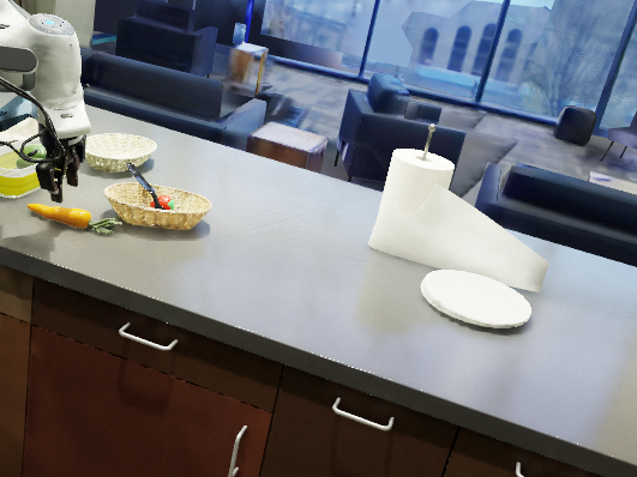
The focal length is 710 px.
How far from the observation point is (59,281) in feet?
4.251

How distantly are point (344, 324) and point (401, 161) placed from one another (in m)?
0.462

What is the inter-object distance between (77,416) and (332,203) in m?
0.828

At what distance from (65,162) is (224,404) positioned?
0.537 metres

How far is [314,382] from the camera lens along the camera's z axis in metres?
1.220

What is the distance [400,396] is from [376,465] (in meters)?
0.159

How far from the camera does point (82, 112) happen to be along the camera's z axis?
4.109 ft

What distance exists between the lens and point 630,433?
1.155m

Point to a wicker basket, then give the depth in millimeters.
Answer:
(132, 198), 1570 millimeters

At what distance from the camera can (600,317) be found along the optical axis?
1558 mm

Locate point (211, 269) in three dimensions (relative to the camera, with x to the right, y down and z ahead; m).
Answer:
(-0.208, 0.060, 1.392)

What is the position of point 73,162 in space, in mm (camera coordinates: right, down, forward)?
(-471, -147, 1377)

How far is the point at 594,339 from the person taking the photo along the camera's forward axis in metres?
1.447

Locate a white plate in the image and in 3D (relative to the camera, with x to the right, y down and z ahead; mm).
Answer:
[496, 309], at (364, 146, 1458)

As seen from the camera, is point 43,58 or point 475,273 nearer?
point 43,58

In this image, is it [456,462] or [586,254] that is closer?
[456,462]

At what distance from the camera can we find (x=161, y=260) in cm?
138.2

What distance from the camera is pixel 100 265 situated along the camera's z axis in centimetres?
131.5

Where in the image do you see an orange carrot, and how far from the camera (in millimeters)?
(83, 216), 1422 millimeters

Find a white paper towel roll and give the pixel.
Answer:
[438,242]
